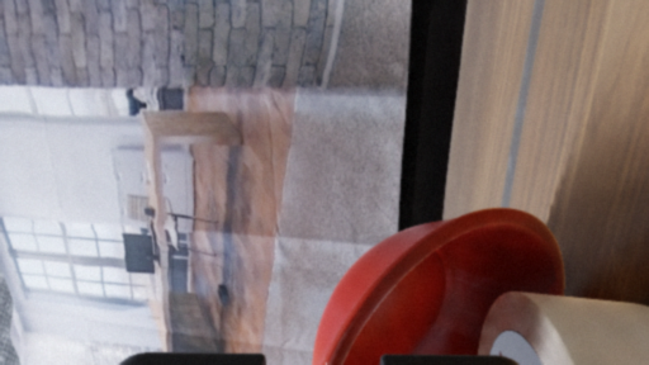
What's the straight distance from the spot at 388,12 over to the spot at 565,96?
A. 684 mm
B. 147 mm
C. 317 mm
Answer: C
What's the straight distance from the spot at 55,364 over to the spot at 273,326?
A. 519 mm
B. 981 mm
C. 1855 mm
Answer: A
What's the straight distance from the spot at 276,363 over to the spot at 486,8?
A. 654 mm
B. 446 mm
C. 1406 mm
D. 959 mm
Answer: A
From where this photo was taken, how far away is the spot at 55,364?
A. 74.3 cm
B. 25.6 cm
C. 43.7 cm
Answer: A
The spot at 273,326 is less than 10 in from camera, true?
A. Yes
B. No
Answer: B
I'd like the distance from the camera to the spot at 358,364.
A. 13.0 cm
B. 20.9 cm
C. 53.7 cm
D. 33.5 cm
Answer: B
